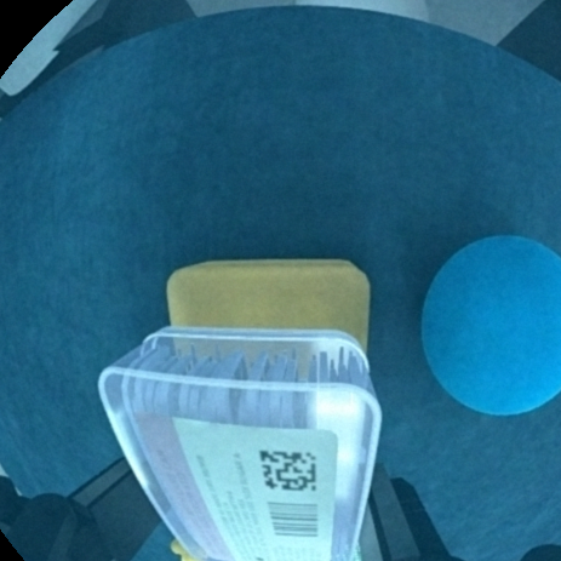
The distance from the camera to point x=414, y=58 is 8.7 cm.
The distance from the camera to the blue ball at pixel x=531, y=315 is 4.5 cm.
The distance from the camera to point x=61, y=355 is 14.4 cm.
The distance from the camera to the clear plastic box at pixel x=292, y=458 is 4.1 cm.
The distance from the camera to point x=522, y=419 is 10.4 cm.
